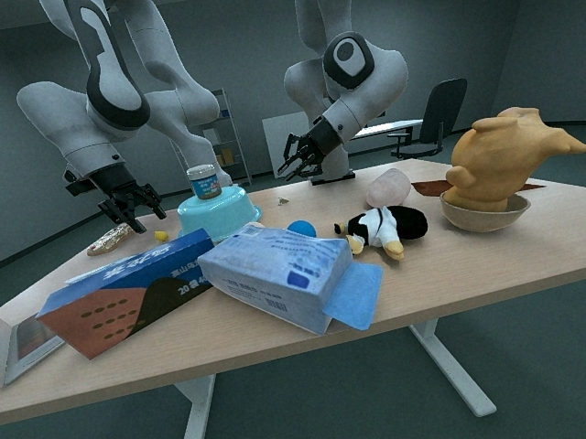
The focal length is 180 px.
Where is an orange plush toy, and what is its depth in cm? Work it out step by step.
Location: (481, 177)
Opposite edges: (476, 120), (523, 184)
Size in the image = sqrt((523 - 476)**2 + (184 - 120)**2) = 79 px
Actual size ~ 12.0 cm
Depth = focal length * actual size / size in the image = 180 * 12.0 / 79 = 27.3 cm
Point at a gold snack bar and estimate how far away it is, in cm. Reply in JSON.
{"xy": [111, 242], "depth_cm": 53.7}
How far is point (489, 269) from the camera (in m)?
0.260
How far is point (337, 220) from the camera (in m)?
0.456
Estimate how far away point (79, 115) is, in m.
0.391
